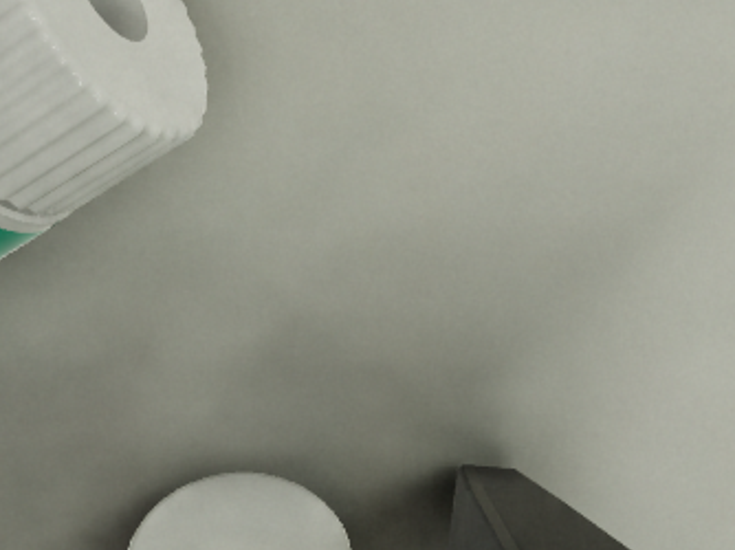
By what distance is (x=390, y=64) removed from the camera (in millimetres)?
103

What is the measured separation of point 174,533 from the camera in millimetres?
126

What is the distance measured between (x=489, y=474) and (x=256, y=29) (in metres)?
0.047

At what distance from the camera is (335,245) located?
0.114 metres

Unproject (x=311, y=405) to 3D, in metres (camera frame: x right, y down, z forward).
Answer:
(-0.005, 0.011, 0.127)

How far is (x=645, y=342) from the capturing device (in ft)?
0.402

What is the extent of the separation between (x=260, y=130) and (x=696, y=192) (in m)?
0.033

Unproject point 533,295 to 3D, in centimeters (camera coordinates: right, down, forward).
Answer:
(1.3, 0.2, 11.8)

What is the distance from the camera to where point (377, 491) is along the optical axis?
0.444ft

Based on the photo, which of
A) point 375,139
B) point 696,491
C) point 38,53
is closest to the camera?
point 38,53

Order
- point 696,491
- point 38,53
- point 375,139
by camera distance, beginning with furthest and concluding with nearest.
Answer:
point 696,491 → point 375,139 → point 38,53

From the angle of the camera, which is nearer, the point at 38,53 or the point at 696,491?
the point at 38,53

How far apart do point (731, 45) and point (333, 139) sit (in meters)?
0.028

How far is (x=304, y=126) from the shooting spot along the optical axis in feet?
0.348

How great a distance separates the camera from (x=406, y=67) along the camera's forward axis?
0.338ft

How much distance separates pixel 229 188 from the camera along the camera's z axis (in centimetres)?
11.0

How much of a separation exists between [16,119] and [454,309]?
0.158 feet

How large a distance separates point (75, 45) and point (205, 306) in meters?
0.041

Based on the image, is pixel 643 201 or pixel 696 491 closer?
pixel 643 201

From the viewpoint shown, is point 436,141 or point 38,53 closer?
point 38,53

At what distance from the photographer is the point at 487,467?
0.130 metres

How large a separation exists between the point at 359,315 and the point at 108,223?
22 mm

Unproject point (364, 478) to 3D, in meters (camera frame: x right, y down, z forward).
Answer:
(0.000, 0.019, 0.134)
